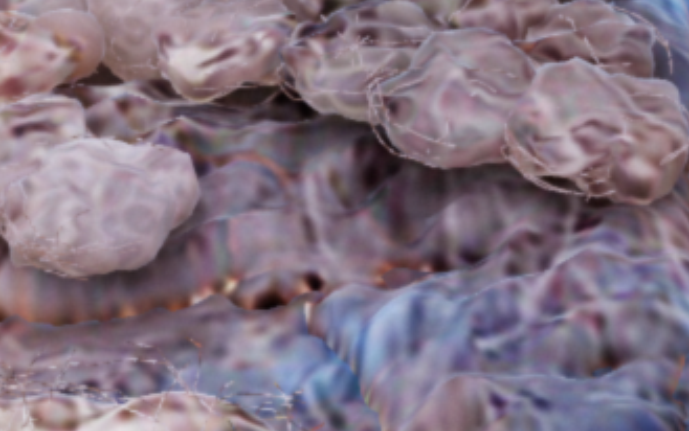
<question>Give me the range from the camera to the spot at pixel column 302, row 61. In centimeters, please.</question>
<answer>61 centimetres</answer>
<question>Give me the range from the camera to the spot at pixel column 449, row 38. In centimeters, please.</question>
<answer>61 centimetres</answer>
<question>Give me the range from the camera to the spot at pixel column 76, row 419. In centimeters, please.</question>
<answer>49 centimetres</answer>
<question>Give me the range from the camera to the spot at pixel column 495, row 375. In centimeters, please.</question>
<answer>54 centimetres</answer>
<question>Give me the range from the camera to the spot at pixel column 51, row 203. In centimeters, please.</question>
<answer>58 centimetres</answer>
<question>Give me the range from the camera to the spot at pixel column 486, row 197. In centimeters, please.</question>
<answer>59 centimetres</answer>
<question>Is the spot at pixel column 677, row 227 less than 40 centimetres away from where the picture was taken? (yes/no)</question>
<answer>no</answer>
